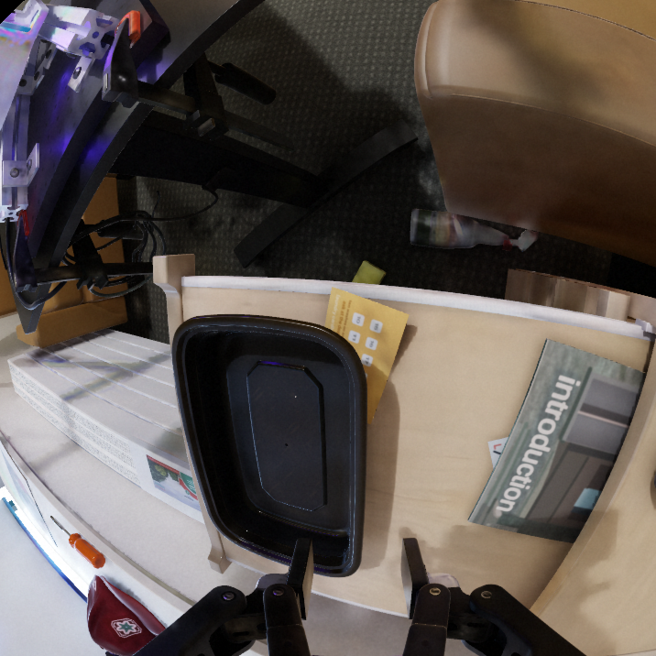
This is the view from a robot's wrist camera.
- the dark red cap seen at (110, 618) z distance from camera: 37.1 cm
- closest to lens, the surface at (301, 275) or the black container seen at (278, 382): the black container seen at (278, 382)
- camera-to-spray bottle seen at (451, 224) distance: 76.6 cm
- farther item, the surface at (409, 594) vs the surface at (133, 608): the surface at (133, 608)
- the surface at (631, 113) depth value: 12.3 cm
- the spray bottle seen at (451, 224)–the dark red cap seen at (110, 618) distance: 113.2 cm
